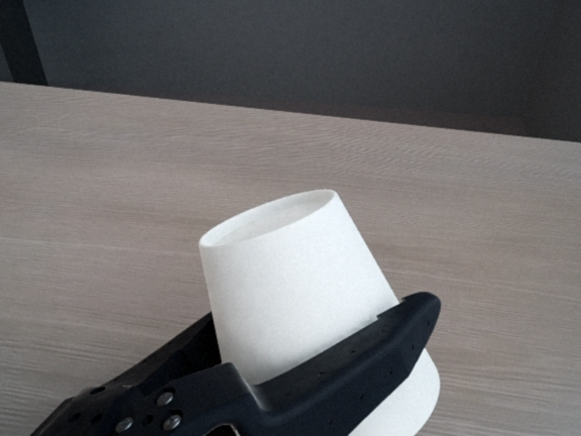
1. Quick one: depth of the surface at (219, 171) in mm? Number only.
378
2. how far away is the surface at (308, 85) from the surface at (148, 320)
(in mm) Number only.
1872
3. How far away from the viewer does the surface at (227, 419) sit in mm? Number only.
111
